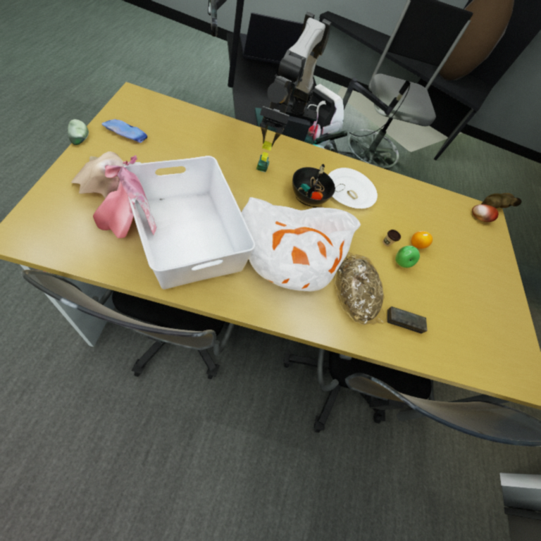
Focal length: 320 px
Q1. Can you tell me which is farther away, the chair at pixel [420, 22] or the white bag at pixel [314, 239]? Tell me briefly.
A1. The chair, I'd say.

Q2. Let me check the distance from the white bag at pixel [314, 239] to the point at [439, 15]. Tell me briefly.
A2. About 2.15 m, straight-line.

Q3. Compute the norm of the vector from the point at [497, 241] to the chair at pixel [420, 22]. Tell me briefly.
A3. Straight line: 1.69 m.

Q4. Could you estimate how far the dark grey long box at pixel [401, 320] is from the camera? Tell me briefly.
A4. About 1.03 m from the camera.

Q5. I'd like the distance from the camera to the white plate at pixel [358, 184]. Tell me briefly.
A5. Around 1.37 m.

Q6. Need depth of the white plastic bin at pixel [199, 244] from the camera. Answer in a sentence.
A6. It's roughly 1.04 m from the lens.

Q7. How far does the point at [403, 304] lie from the point of view of this shot? Tell me briefly.
A7. About 1.10 m from the camera.

